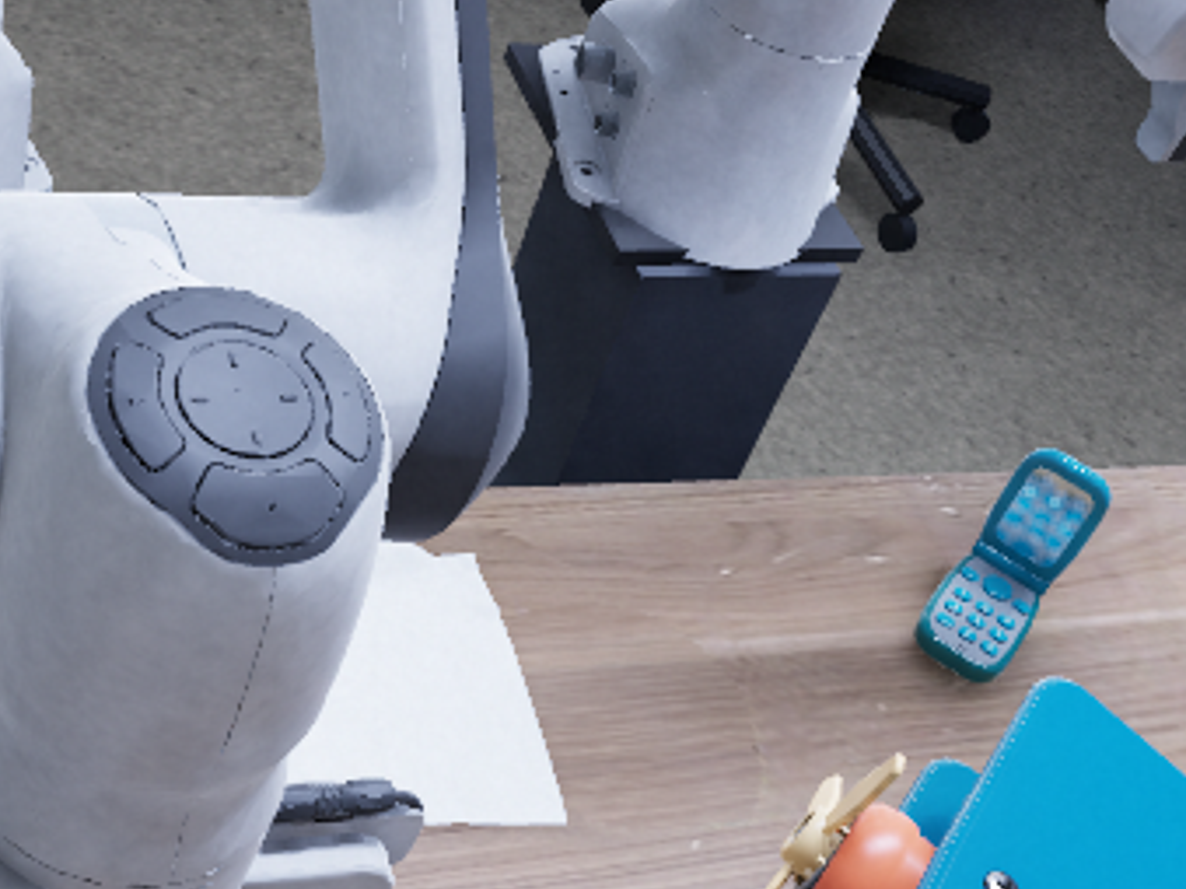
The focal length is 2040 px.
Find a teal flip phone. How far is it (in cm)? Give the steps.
Location: (977, 607)
Edge pixels: (945, 668), (1080, 465)
Size in pixels = sqrt((1080 - 945)^2 + (668 - 465)^2) = 244 px
True size: about 12.2 cm
Depth = focal length * true size / size in pixels = 2040 * 12.2 / 244 = 102.0 cm
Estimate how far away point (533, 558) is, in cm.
101.5
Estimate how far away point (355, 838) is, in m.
0.60
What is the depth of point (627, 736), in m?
0.95
